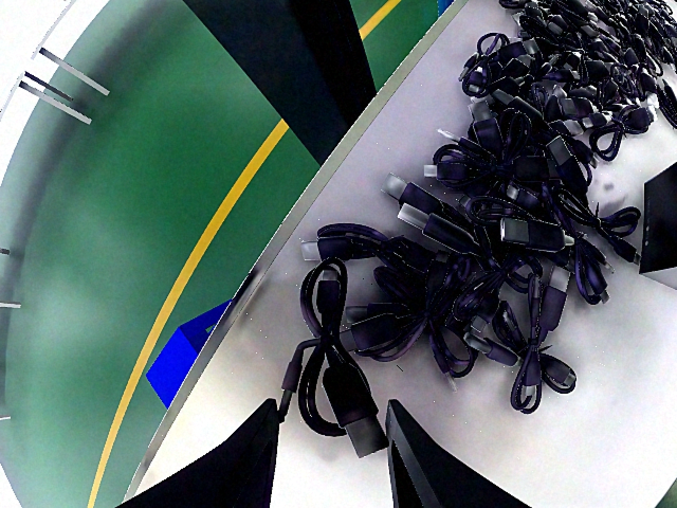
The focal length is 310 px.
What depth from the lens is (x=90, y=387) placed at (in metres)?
1.251

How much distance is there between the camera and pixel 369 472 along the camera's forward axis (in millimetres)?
160

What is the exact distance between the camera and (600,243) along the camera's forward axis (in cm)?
14.3

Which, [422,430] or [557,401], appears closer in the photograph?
[422,430]

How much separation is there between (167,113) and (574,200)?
1.759 metres

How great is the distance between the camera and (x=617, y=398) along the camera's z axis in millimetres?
123

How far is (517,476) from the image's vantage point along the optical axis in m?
0.134

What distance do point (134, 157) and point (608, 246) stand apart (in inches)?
73.17

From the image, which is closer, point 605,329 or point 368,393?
point 368,393

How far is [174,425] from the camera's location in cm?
20.2

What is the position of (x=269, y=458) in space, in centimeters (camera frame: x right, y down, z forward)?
(-2.3, 6.8, 8.5)

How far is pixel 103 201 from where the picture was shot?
4.607 ft

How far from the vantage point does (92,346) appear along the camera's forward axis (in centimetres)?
127.4

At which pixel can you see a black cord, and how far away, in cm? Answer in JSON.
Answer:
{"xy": [349, 398], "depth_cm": 10.3}

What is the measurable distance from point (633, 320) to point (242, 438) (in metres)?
0.223

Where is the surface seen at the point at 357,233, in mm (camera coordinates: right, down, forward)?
(11, -12, 183)

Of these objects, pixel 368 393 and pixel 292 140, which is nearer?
pixel 368 393

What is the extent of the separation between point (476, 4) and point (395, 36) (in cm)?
112.5
